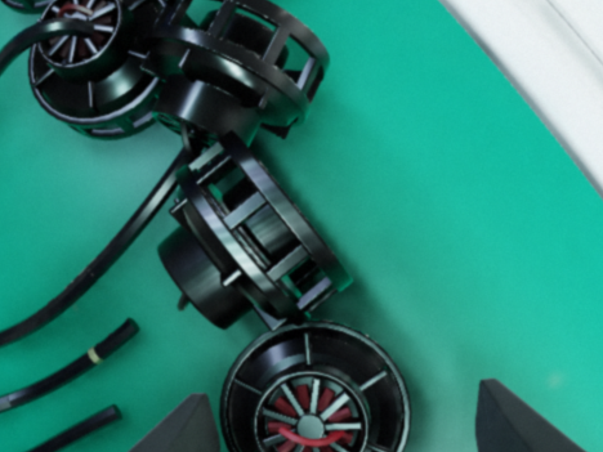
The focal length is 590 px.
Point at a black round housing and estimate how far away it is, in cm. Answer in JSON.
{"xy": [315, 424], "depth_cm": 10.0}
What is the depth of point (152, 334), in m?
0.13
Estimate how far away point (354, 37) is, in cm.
14.2
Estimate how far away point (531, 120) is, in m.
0.14
